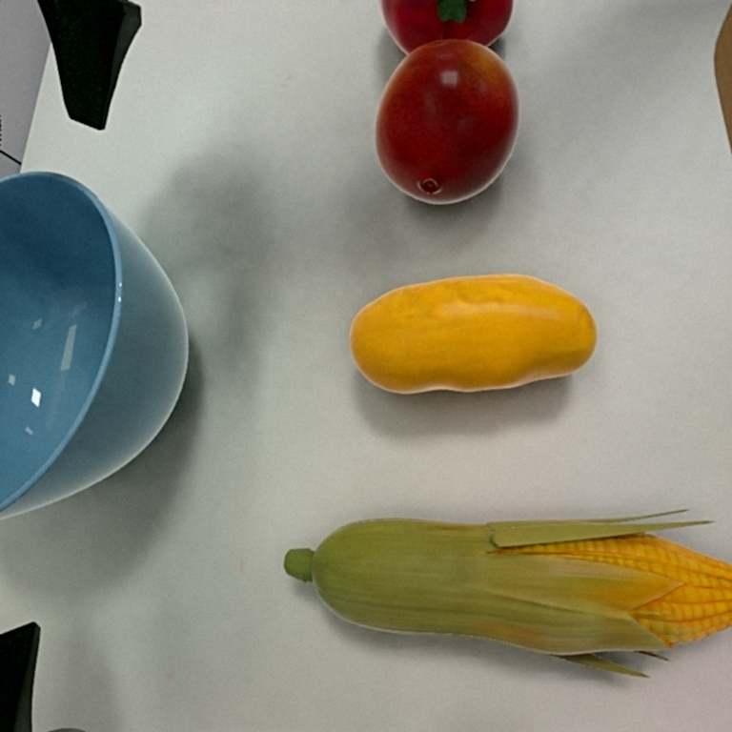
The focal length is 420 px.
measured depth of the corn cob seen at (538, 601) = 6.3 inches
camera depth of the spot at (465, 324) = 7.3 inches
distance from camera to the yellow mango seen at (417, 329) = 7.5 inches
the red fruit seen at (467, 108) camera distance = 7.8 inches
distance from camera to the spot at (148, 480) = 11.4 inches
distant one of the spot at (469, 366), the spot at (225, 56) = the spot at (225, 56)
